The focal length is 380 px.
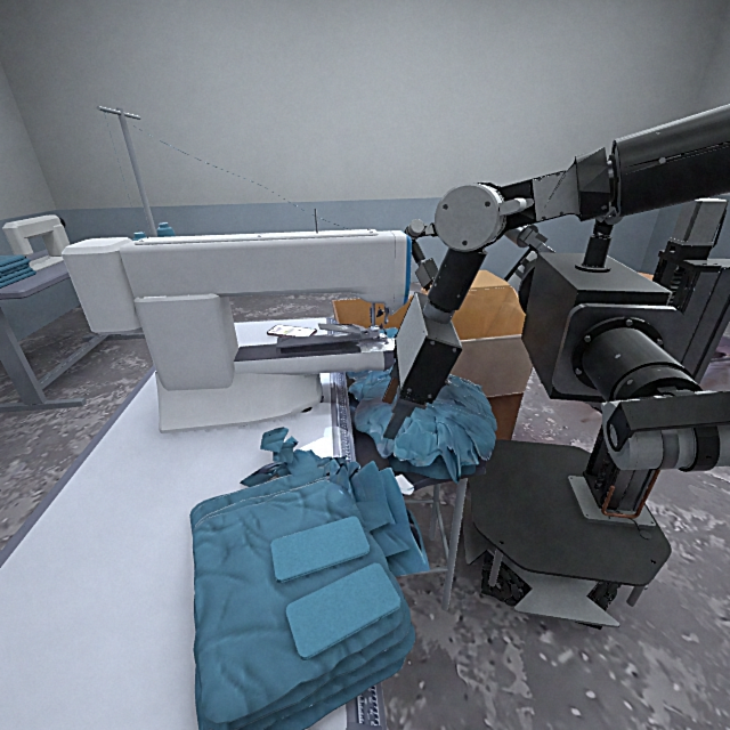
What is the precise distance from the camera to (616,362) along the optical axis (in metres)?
0.628

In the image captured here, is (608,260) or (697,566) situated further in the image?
(697,566)

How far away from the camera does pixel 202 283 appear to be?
2.400 feet

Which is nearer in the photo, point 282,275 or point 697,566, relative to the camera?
point 282,275

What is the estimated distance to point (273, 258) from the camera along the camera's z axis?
0.723 m

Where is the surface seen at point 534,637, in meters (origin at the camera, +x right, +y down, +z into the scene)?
(0.505, 0.811, 1.126)

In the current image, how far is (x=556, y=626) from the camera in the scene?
115.0cm

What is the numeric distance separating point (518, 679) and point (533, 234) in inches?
52.91

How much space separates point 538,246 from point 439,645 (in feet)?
4.166

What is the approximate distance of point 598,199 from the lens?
0.313 m

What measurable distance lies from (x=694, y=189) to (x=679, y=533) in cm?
165.8

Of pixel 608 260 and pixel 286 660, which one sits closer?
pixel 286 660

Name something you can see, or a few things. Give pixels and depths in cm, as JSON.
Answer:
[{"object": "white industrial sewing machine", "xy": [187, 338], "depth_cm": 76.7}, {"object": "blue rounded rectangle", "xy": [323, 617], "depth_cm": 40.3}]

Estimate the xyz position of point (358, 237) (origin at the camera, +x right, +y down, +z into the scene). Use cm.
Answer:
(-1.2, -24.5, 72.8)

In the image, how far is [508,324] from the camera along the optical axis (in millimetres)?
1777

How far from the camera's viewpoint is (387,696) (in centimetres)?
100.9

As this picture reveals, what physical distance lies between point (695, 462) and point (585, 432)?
64.64 inches

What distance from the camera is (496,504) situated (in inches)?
45.63
